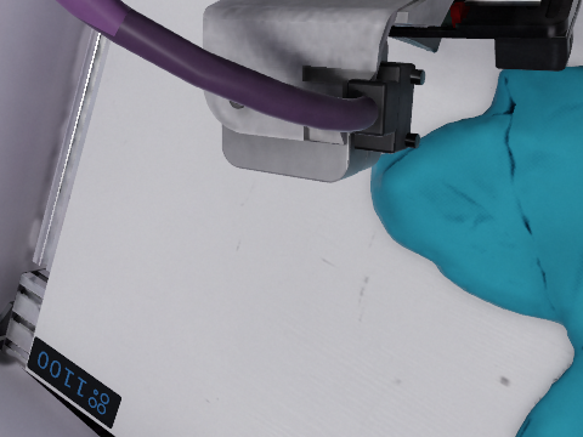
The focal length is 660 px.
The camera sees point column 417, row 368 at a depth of 45 centimetres.
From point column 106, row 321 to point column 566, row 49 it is 48 centimetres.
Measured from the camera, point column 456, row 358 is 44 centimetres away.
